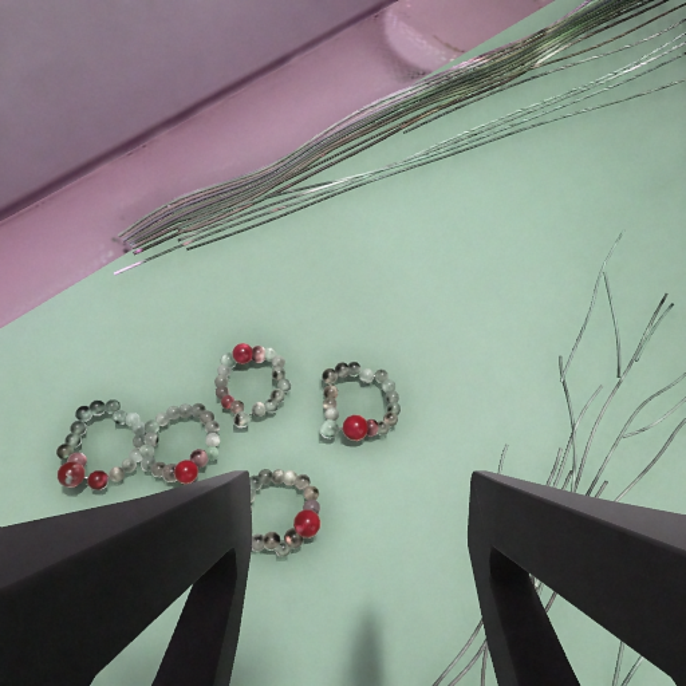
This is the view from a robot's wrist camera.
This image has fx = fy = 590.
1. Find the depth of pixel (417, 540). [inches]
6.9 inches
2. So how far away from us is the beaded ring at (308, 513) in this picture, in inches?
6.7 inches
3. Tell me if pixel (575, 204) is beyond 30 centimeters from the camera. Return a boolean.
false
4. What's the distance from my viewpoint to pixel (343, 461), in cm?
18.4 centimeters
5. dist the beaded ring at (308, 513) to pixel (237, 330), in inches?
2.7 inches
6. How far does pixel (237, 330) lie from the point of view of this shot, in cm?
20.4 centimeters
